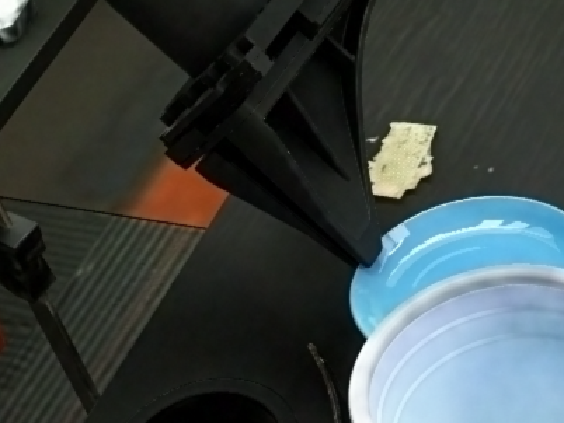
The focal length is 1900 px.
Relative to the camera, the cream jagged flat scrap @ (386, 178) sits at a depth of 34.4 inches.
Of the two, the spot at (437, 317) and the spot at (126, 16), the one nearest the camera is the spot at (437, 317).
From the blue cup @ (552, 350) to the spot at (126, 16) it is 9.1 inches.
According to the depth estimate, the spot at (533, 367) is 26.2 inches from the camera.
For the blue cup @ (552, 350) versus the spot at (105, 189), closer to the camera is the blue cup @ (552, 350).
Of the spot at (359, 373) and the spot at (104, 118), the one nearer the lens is the spot at (359, 373).
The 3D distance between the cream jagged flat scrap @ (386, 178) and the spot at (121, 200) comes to 49.4 inches.
